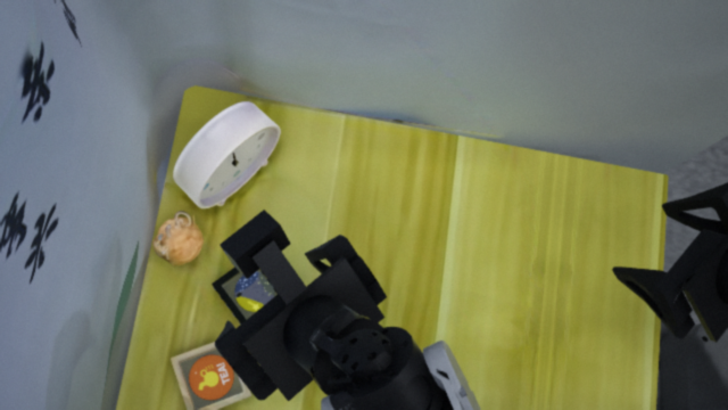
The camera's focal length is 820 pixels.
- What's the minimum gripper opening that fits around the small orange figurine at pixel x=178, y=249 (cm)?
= 5.1
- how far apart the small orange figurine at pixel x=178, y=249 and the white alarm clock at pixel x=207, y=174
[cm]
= 10.1
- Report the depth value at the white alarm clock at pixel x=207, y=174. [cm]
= 82.5
